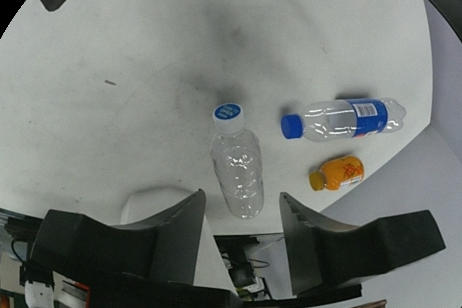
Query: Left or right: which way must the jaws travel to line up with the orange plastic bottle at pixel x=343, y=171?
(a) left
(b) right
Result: b
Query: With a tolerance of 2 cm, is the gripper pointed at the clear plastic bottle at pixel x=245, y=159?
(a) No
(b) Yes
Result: a
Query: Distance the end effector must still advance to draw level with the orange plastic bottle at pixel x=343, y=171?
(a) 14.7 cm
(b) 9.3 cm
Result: a
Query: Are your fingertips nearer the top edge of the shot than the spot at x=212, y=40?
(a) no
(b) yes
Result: a
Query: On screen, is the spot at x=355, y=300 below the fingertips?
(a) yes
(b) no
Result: a
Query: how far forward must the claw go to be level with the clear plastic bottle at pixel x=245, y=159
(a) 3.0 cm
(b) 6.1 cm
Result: b
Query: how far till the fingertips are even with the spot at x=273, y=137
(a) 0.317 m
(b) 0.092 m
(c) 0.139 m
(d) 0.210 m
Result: c
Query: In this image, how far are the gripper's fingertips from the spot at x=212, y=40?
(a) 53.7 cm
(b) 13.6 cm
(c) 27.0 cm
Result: b
